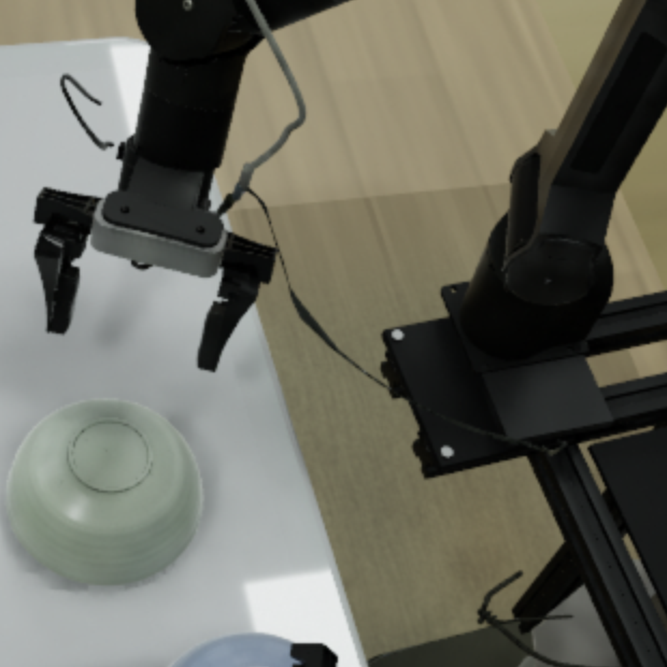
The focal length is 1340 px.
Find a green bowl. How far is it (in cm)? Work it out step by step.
Pixel: (128, 521)
Opposite edges: (6, 491), (201, 491)
Size in pixels = 201 − 6 = 195 px
Physical size ≈ 12.6 cm
Distance from the camera = focal length × physical size ÷ size in pixels = 1340 × 12.6 ÷ 195 = 86.6 cm
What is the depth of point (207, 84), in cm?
77.3
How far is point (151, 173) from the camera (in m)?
0.791
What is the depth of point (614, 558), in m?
1.003
